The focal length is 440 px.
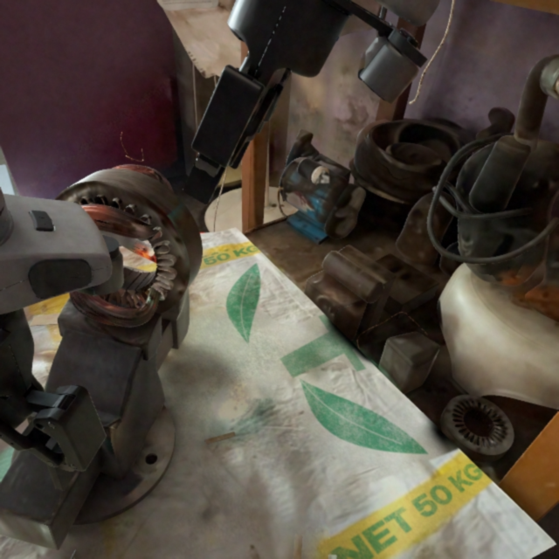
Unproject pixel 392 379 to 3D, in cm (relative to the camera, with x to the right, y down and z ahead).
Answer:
(18.4, 16.3, 70.9)

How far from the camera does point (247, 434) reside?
20.72 inches

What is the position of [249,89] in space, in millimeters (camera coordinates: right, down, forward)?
(-19, -119, 272)

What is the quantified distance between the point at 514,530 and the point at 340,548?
0.20 meters

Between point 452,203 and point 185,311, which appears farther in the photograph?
point 452,203

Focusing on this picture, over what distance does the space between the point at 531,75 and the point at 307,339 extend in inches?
17.15

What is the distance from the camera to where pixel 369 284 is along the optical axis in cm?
69.4

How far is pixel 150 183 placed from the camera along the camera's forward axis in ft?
1.34

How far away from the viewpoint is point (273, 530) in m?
0.45

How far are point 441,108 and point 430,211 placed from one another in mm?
538

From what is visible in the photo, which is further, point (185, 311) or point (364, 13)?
point (185, 311)

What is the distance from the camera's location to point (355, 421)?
558mm

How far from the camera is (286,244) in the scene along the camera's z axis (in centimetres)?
98.8

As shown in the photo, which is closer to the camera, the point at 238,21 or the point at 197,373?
the point at 238,21

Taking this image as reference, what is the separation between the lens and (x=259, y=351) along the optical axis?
0.63 meters

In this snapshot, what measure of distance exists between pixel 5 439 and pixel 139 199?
8.40 inches

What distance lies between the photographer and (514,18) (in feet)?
2.85
